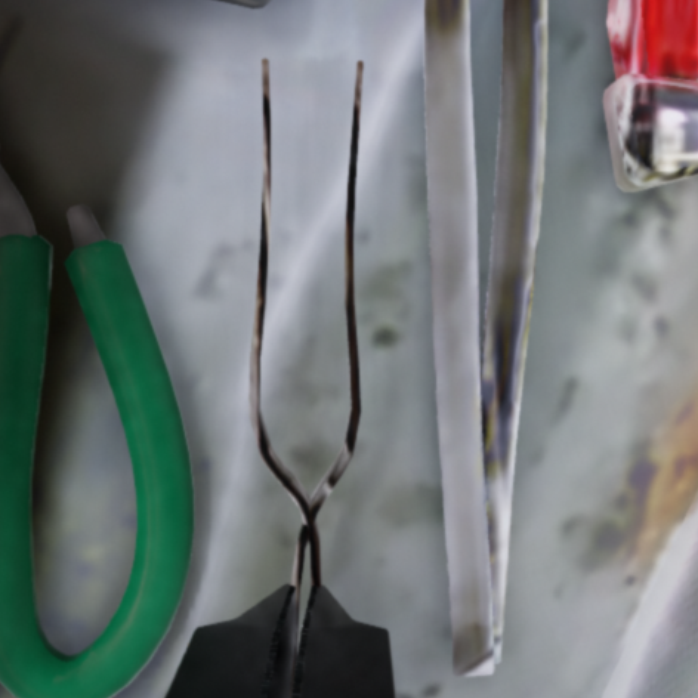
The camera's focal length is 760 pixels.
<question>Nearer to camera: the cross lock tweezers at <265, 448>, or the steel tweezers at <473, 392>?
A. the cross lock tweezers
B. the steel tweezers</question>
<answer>A.</answer>
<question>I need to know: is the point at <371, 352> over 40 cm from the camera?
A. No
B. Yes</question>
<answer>A.</answer>
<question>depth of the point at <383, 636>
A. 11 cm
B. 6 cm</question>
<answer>A.</answer>
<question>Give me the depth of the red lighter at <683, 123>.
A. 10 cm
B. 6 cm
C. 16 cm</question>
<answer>C.</answer>
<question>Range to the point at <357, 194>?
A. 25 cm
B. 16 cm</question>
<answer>B.</answer>
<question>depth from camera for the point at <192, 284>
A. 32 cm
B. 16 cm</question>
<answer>B.</answer>
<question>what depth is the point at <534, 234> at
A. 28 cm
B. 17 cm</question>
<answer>B.</answer>
